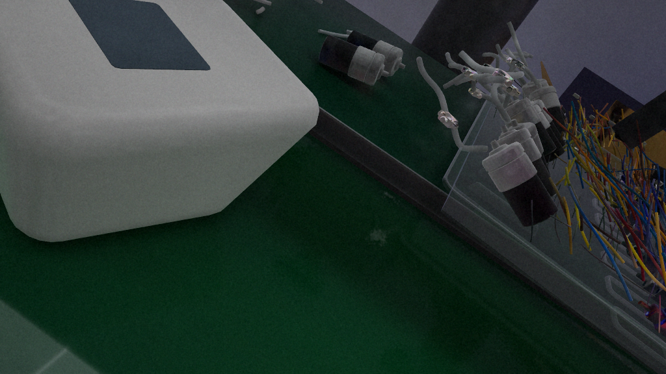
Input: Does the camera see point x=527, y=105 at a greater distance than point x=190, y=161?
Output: yes
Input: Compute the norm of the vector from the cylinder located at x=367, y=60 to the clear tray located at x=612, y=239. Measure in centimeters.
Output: 22.1 cm
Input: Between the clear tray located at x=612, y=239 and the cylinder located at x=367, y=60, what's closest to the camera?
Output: the clear tray
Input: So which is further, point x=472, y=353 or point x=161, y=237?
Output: point x=472, y=353
